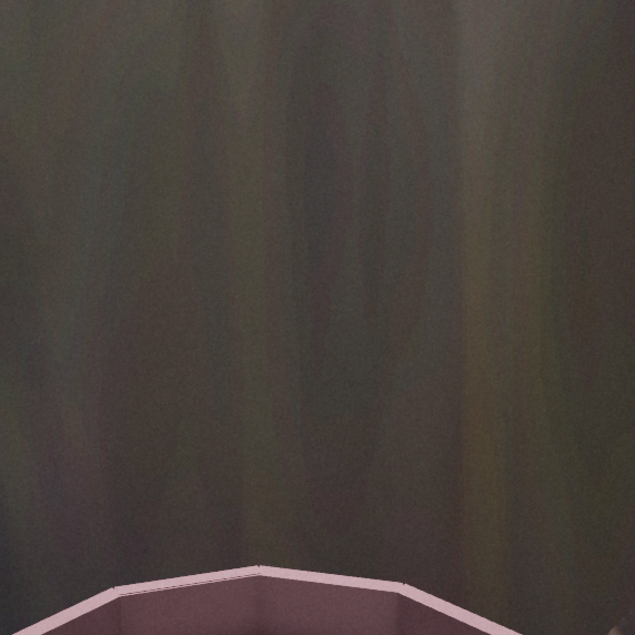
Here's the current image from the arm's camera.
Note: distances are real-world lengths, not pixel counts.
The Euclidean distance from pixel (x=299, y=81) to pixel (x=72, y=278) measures 8.3 inches.
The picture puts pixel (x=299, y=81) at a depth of 21.7 inches.
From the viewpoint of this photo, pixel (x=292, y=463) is 23.6 inches away.
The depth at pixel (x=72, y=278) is 23.6 inches.
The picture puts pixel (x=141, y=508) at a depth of 25.1 inches.
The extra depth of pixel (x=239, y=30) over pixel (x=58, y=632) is 18.5 inches.
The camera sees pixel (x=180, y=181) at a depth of 22.8 inches.
